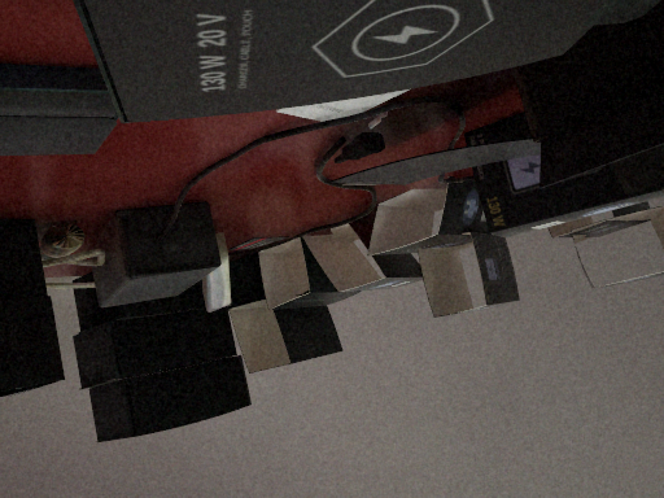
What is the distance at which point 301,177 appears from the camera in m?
0.671

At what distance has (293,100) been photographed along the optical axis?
0.265m

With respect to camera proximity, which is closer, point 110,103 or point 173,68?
point 173,68

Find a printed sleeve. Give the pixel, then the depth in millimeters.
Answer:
[659,226], 858 millimeters

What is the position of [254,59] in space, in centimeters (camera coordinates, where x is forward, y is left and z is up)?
(22.4, 2.5, 6.2)

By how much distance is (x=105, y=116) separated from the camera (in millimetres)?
392

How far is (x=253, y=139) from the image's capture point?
1.741 ft

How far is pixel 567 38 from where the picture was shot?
0.906 feet

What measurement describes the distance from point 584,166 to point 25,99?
0.306 meters

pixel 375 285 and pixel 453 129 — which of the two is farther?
pixel 375 285

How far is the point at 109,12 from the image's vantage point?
18.4 centimetres

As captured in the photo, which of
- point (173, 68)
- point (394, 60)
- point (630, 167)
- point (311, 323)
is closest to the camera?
point (173, 68)

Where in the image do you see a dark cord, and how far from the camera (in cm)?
(178, 202), 60.2 cm

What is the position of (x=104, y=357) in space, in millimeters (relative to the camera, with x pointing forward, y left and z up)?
(853, 281, -134)

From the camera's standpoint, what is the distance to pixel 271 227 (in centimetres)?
87.7

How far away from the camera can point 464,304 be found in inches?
40.47

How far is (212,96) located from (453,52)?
0.090 meters

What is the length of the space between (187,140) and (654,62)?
308 millimetres

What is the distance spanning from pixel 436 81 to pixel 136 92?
11.9 centimetres
